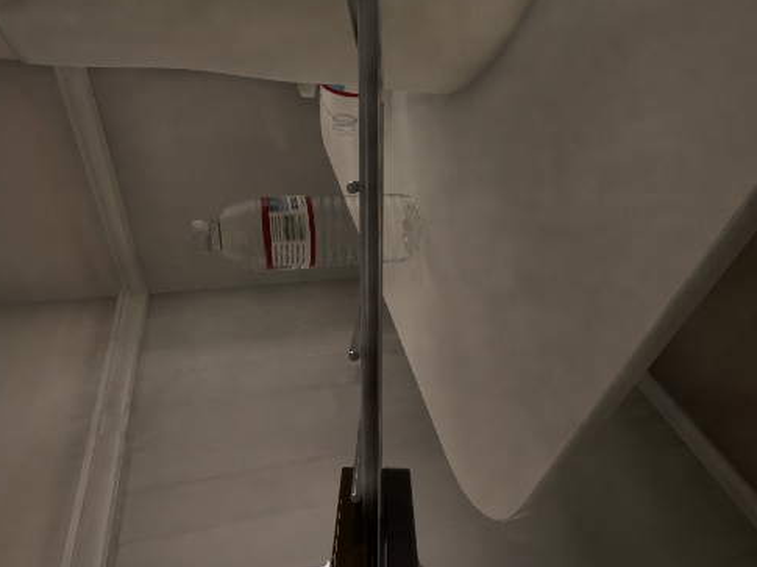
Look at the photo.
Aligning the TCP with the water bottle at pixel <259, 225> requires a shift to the left.
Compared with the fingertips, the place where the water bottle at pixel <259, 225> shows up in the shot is higher.
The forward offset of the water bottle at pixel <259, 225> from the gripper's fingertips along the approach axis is 274 mm.
